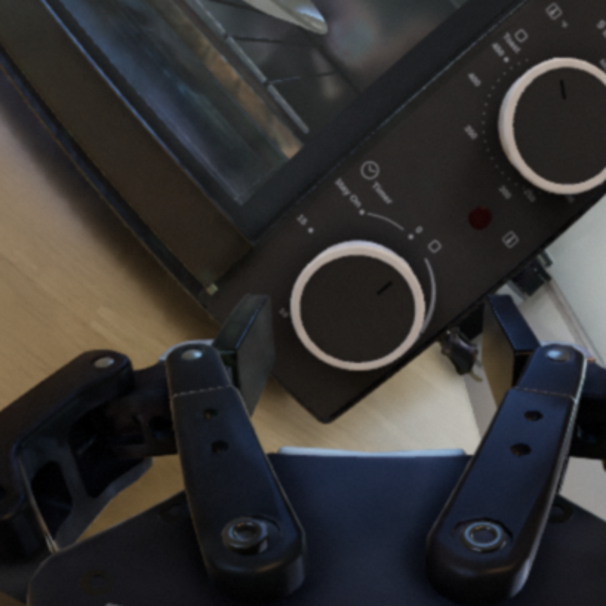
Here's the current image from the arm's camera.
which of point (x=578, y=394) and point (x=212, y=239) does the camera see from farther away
Point (x=212, y=239)

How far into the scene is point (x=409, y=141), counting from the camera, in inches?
Approximately 6.5 in

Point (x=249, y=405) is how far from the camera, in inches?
Approximately 5.0 in

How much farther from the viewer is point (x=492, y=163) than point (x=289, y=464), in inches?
Approximately 3.4 in

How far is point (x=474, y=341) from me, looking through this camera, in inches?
Approximately 75.2 in

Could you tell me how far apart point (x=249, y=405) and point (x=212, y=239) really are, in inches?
Approximately 2.9 in

